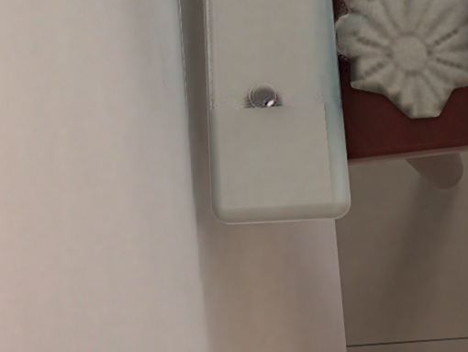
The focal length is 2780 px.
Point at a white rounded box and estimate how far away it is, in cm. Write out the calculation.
Position in the image: (282, 134)
Endpoints: (205, 54), (336, 47)
Apparent span = √((336 − 205)² + (54 − 47)²) = 131 px
Real span ≈ 7.3 cm
Distance = focal length × real span ÷ apparent span = 2780 × 7.3 ÷ 131 = 154.9 cm
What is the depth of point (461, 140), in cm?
155.3
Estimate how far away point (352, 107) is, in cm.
156.1
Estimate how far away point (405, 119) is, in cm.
155.7
